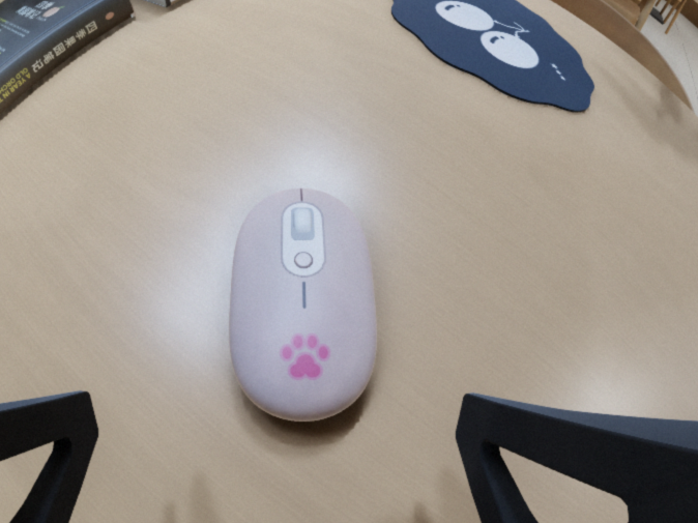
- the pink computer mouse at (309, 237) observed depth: 16 centimetres
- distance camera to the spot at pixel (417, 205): 21 centimetres
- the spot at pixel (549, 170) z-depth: 24 centimetres
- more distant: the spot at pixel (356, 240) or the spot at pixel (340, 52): the spot at pixel (340, 52)
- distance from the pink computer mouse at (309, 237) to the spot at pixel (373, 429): 9 centimetres
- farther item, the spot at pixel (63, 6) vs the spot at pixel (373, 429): the spot at pixel (63, 6)
